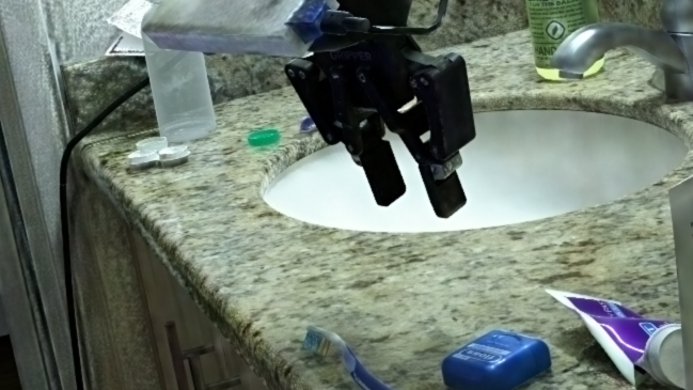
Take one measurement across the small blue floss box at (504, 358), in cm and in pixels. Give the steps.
Real size ≈ 5.4 cm
Opposite edges: (451, 388), (539, 339)
Apparent size = √((539 − 451)² + (388 − 339)²) = 101 px
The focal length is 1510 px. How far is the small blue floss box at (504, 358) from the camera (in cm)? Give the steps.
Depth = focal length × real size ÷ apparent size = 1510 × 5.4 ÷ 101 = 80.7 cm
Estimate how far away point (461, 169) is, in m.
1.50
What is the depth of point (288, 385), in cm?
88.0
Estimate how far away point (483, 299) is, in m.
0.94
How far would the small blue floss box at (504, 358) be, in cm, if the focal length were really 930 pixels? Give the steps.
Depth = focal length × real size ÷ apparent size = 930 × 5.4 ÷ 101 = 49.7 cm
